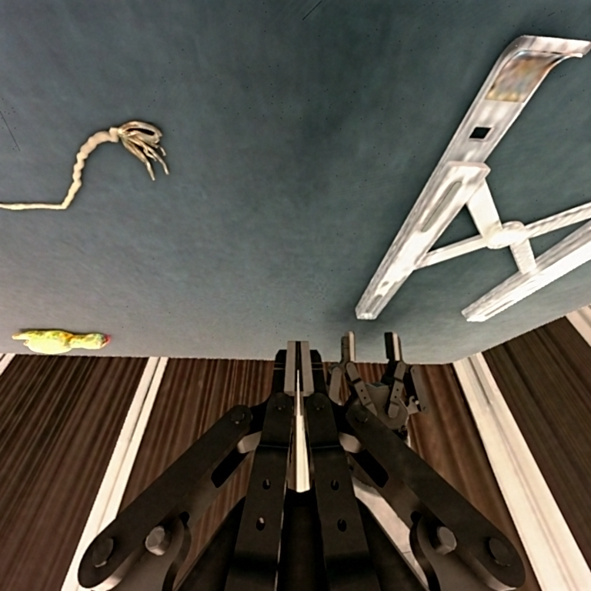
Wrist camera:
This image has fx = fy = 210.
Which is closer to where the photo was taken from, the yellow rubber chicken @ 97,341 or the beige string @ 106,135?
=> The beige string.
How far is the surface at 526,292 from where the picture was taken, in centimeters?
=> Roughly 26.4 cm.
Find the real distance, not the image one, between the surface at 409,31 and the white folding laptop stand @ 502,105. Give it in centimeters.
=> Roughly 7.1 cm.
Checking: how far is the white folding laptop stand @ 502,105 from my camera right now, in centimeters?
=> Roughly 12.4 cm.
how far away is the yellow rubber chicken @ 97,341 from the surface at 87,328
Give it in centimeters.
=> Roughly 2.7 cm.
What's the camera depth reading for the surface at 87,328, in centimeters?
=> Roughly 38.3 cm.
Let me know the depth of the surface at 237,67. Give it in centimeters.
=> Roughly 11.5 cm.
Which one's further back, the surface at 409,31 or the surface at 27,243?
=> The surface at 27,243.
